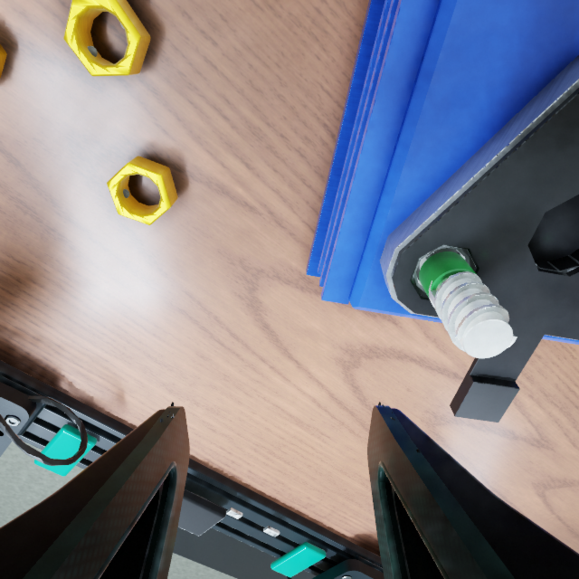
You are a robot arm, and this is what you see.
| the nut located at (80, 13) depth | 17.5 cm |
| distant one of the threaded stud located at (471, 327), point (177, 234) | Point (177, 234) |
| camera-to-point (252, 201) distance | 23.3 cm |
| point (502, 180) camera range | 15.1 cm |
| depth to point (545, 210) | 15.7 cm |
